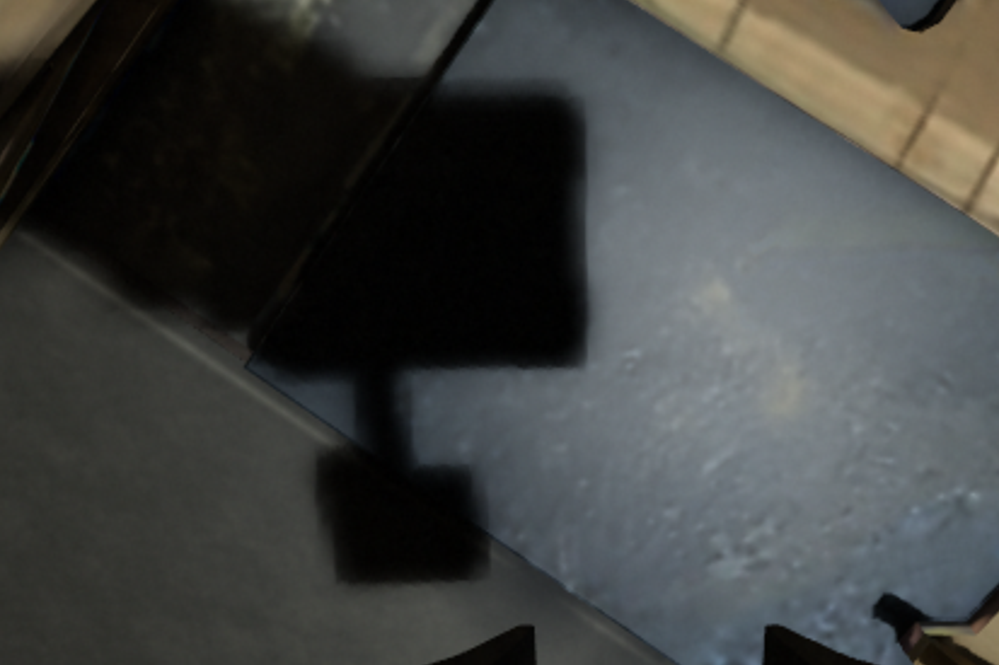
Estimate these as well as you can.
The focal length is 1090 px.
**Question:** Distance, please: fingertips to the point at <642, 226>. (Unit: centimetres)
**Answer:** about 17.7 cm

**Question:** how much further does the gripper need to advance to be level with the point at <821, 252>
(Unit: centimetres)
**Answer:** about 17.4 cm

**Question:** Where does the point at <821, 252> lie vertically with respect to the gripper's line of approach, according to the wrist camera in centimetres?
**Answer:** 4.0 cm up

**Question:** Compute the lateral displacement of the point at <821, 252> from the center of the fingertips. (Unit: centimetres)
**Answer:** 5.4 cm right

